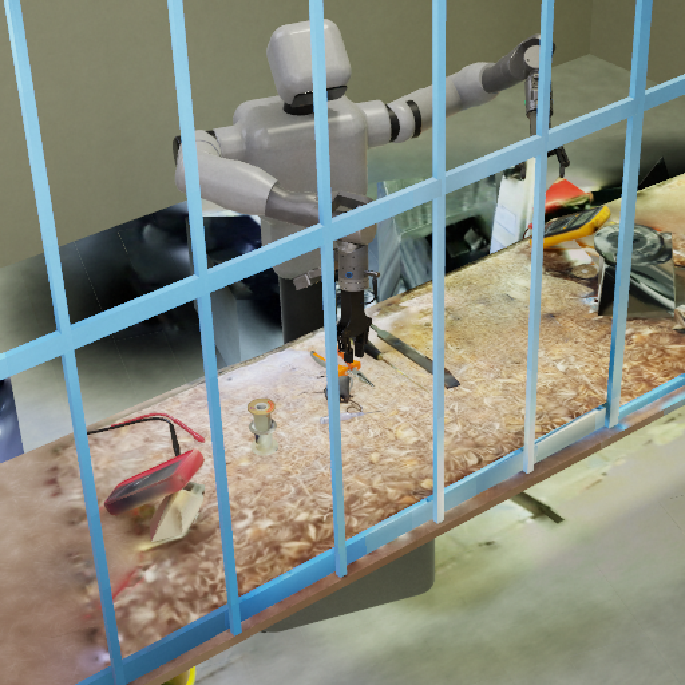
Query: For my depth test, please say which of the blue metal grille at (351, 224) and the red multimeter at (167, 518) is the farther object.
a) the blue metal grille
b) the red multimeter
Result: b)
Query: Which of these two is further from the camera: the grey flat file at (389, 337), the surface at (436, 174)?
a) the surface at (436, 174)
b) the grey flat file at (389, 337)
Result: b)
Query: What's the distance from my viewpoint to the surface at (281, 46)?
a) 10 ft
b) 20 ft
Result: a)
Query: At what distance from the camera does the surface at (604, 406) appear?
a) 3 ft
b) 10 ft
c) 6 ft
d) 16 ft
Result: b)
Query: What depth does the camera see the surface at (126, 670) at?
a) 8 ft
b) 4 ft
Result: a)
